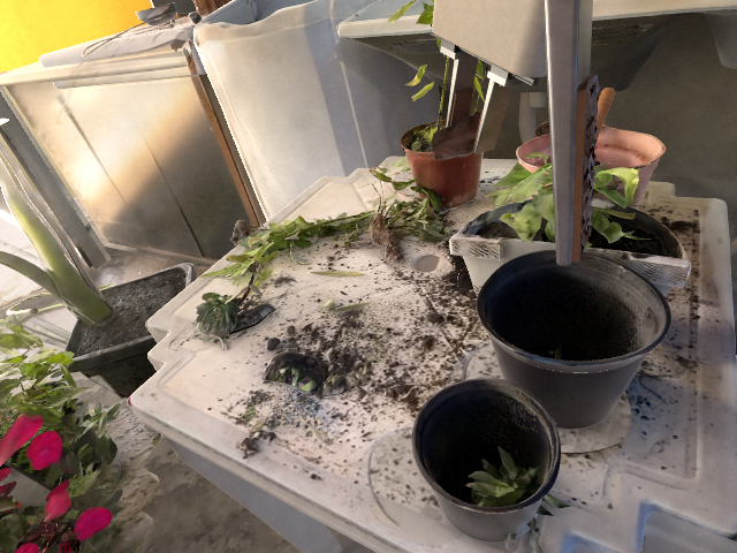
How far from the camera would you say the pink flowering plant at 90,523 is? 72.3 cm
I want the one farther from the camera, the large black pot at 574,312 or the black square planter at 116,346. The black square planter
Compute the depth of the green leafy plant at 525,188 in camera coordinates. 44.1 cm
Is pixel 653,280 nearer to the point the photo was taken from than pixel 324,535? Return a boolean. True
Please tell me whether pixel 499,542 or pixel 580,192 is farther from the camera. Pixel 499,542
